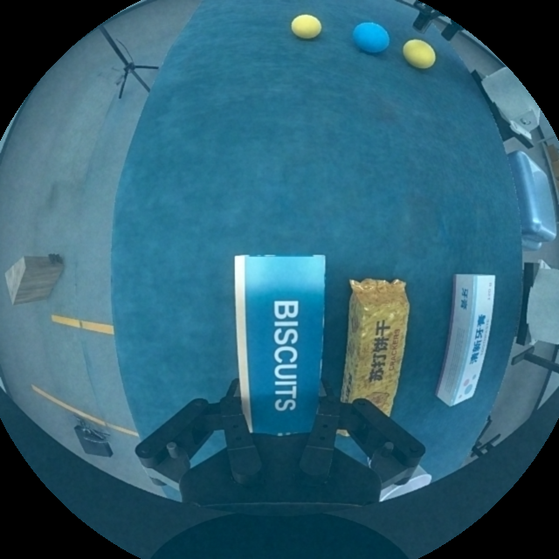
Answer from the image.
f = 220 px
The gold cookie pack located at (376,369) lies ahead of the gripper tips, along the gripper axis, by 3.4 cm.
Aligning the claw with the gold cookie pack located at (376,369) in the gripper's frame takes 9.9 cm right and 1.0 cm down.
